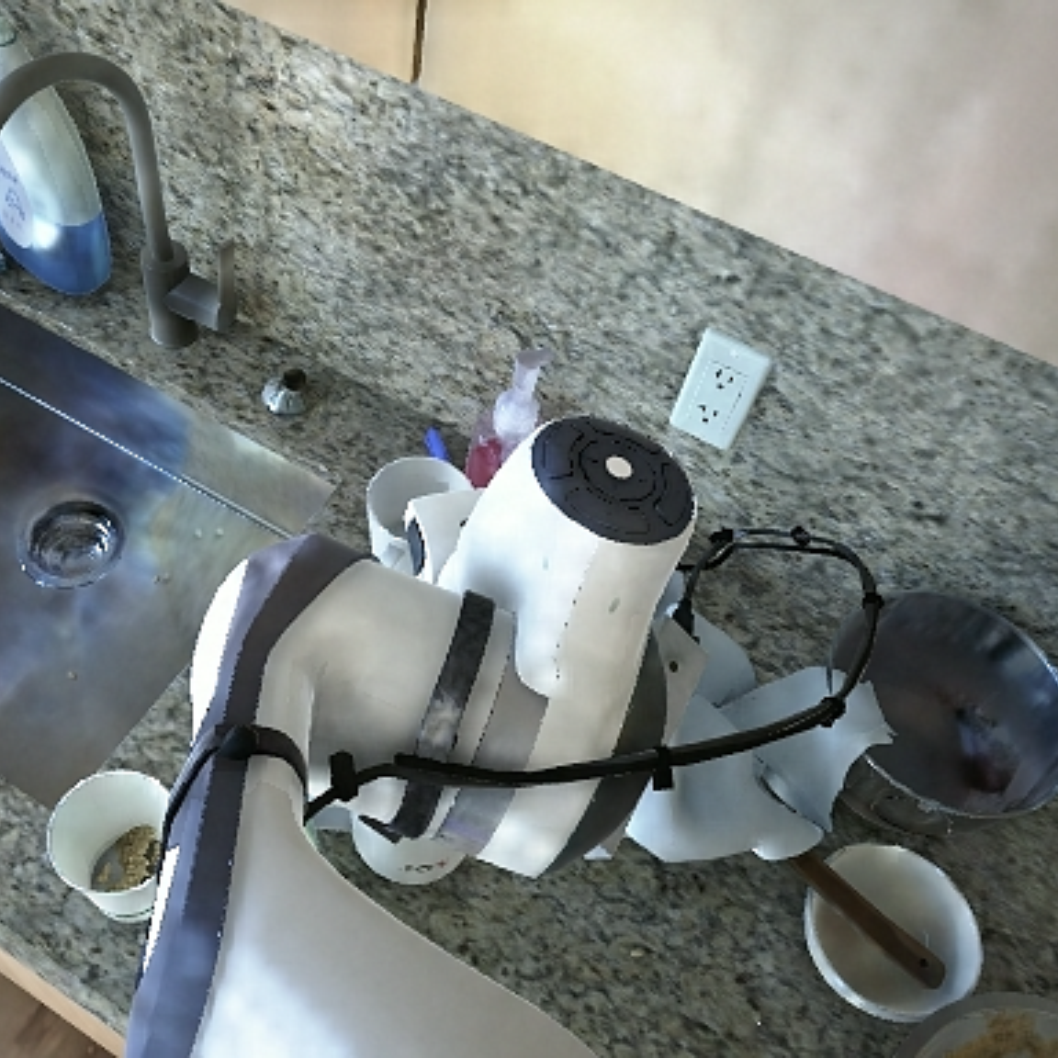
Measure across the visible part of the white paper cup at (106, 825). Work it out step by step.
Actual span ≈ 8.8 cm
Edge pixels: (96, 903), (114, 772)
Span in the image = √((114 − 96)² + (903 − 772)²) = 132 px
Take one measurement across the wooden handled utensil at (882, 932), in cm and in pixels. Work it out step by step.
Actual span ≈ 13.6 cm
Edge pixels: (793, 856), (942, 983)
Span in the image = √((942 − 793)² + (983 − 856)²) = 196 px
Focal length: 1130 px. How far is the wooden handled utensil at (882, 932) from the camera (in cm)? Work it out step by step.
Depth = focal length × actual span ÷ span in the image = 1130 × 13.6 ÷ 196 = 78.4 cm
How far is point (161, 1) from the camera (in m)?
0.937
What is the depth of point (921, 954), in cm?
82.0
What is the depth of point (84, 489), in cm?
126.4
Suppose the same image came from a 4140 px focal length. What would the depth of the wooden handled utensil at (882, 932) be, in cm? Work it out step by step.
Depth = focal length × actual span ÷ span in the image = 4140 × 13.6 ÷ 196 = 287.3 cm
